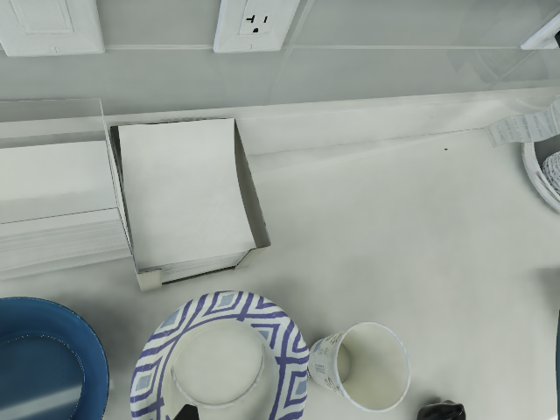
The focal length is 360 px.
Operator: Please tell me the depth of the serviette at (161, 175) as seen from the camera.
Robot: 401 mm
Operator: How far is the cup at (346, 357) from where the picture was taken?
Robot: 477 mm
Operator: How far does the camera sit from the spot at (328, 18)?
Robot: 353 mm
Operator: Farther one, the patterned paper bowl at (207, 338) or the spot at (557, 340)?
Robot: The spot at (557, 340)
